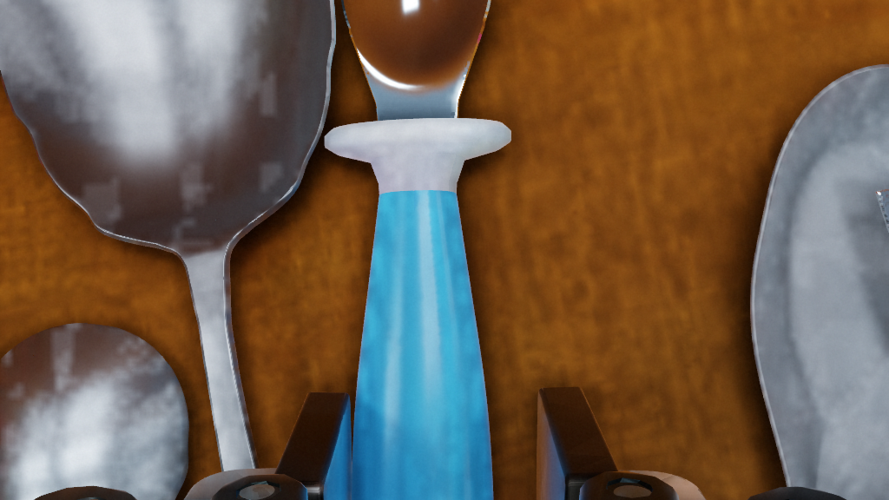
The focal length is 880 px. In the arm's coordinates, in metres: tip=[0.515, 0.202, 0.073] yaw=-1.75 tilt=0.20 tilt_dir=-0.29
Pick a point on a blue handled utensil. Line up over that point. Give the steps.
Blue handled utensil: at (423, 74)
Where the gripper would land: (448, 442)
Gap right in the picture ≈ -0.004 m
Gap up in the picture ≈ 0.066 m
Picture right, in the arm's axes = (cos(yaw), sin(yaw)) = (cos(-1.75), sin(-1.75)) = (-0.178, -0.984)
Picture up, in the arm's axes = (-sin(yaw), cos(yaw)) = (0.984, -0.178)
Move = gap right · picture right + gap up · picture up = -0.004 · (-0.178, -0.984) + 0.066 · (0.984, -0.178) = (0.066, -0.008) m
Target = tip + move = (0.515, 0.202) + (0.066, -0.008) = (0.581, 0.194) m
Length of the move = √(0.066² + (-0.008)²) = 0.066 m
Lined up before moving (within 0.02 m)? 0.066 ≥ 0.02, so no
